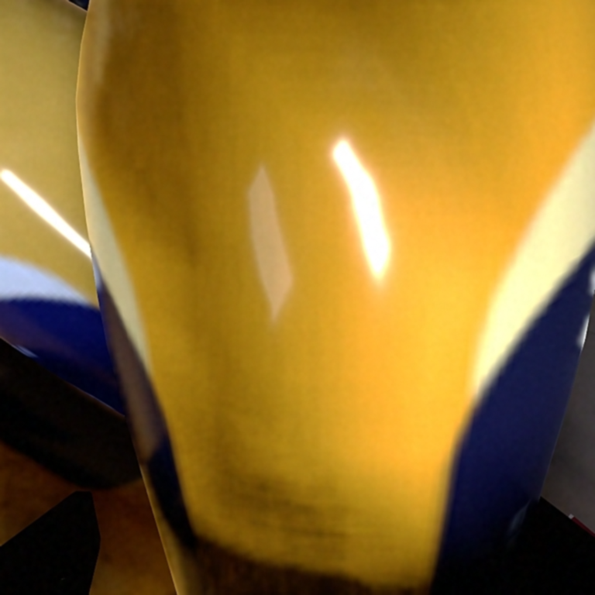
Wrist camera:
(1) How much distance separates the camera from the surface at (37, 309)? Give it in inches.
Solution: 4.3 in.
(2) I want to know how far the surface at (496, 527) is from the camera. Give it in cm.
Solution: 7.2 cm.
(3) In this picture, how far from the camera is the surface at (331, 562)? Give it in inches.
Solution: 2.7 in.
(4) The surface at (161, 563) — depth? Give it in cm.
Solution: 14.4 cm.
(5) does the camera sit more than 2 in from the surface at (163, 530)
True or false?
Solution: True.
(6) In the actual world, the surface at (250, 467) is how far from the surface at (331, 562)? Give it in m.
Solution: 0.016 m.
